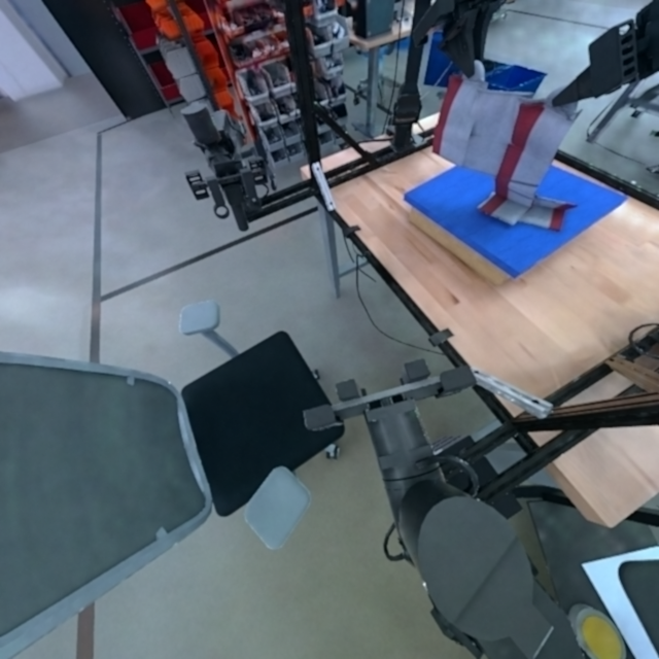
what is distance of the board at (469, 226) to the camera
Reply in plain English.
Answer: The board at (469, 226) sits about 21 in away.
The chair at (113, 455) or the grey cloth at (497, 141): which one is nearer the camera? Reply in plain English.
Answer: The grey cloth sits closer.
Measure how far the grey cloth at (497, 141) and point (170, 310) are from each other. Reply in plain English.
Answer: Roughly 79 in in a straight line.
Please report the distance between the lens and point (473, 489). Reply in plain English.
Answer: It's 7 in away.
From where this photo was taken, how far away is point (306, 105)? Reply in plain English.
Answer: About 23 in.
